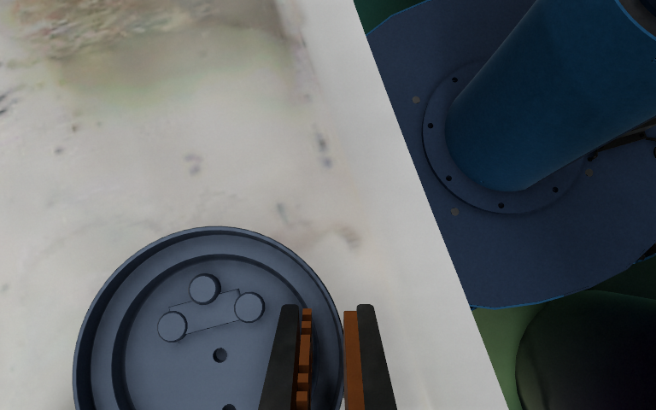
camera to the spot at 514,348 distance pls roughly 34.6 inches
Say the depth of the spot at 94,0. roughly 7.3 inches
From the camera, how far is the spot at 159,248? roughly 4.3 inches
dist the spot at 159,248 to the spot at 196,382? roughly 1.4 inches
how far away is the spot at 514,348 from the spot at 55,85 roughly 36.4 inches
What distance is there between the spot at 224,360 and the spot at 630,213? roughly 28.6 inches
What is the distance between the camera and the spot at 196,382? roughly 4.3 inches
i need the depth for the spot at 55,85 roughly 7.0 inches
